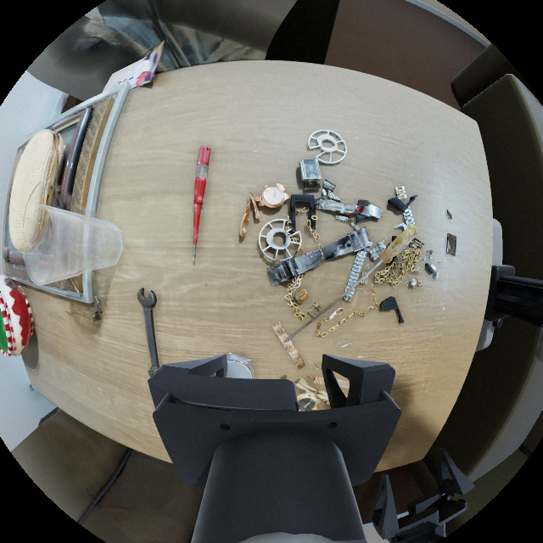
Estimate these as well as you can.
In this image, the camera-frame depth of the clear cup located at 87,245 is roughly 7 in.
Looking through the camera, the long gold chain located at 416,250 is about 9 in away.
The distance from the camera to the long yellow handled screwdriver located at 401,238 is 8 in.
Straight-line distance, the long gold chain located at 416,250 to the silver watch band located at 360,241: 3 in.
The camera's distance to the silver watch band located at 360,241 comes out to 9 in.
